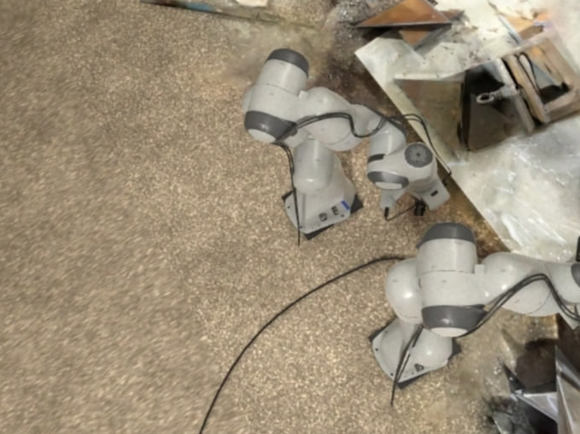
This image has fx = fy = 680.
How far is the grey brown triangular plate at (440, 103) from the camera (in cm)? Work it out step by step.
True span ≈ 14.6 cm
Edge pixels: (426, 120), (461, 91)
Span in pixels = √((461 - 426)² + (120 - 91)²) = 45 px
Depth = focal length × true span / span in pixels = 680 × 14.6 / 45 = 220.6 cm
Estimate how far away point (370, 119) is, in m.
1.650
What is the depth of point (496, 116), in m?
2.074
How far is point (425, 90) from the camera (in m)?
2.180
